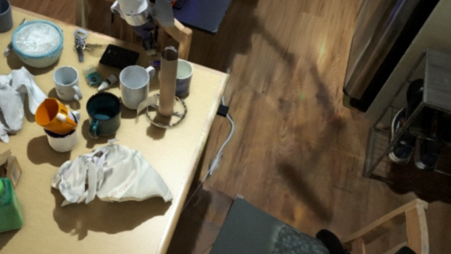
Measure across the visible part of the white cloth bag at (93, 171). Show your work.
Actual size ≈ 26.9 cm
Opposite edges: (56, 173), (155, 170)
Size in the image = √((155 - 56)² + (173 - 170)²) = 99 px
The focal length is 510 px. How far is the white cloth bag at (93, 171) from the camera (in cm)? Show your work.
Distance from the camera = focal length · actual size / size in the image = 510 · 26.9 / 99 = 138.6 cm
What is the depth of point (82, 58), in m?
1.70
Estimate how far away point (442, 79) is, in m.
2.02
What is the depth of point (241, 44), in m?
2.87
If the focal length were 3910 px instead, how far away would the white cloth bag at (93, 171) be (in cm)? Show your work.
Distance from the camera = focal length · actual size / size in the image = 3910 · 26.9 / 99 = 1062.4 cm
